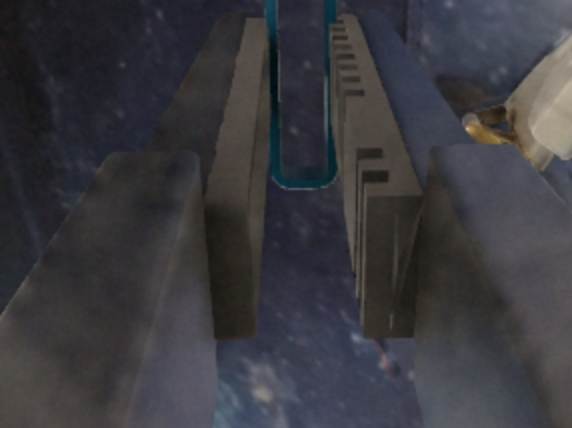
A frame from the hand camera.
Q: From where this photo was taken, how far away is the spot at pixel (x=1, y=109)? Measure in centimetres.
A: 18.2
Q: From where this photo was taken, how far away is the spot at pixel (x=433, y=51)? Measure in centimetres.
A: 17.0
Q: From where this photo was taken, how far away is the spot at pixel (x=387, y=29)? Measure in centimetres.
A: 8.5
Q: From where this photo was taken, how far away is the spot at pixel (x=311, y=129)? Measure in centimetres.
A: 17.6
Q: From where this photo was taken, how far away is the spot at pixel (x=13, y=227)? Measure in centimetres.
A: 18.7
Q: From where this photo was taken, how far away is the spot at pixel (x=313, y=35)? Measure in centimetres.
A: 17.2
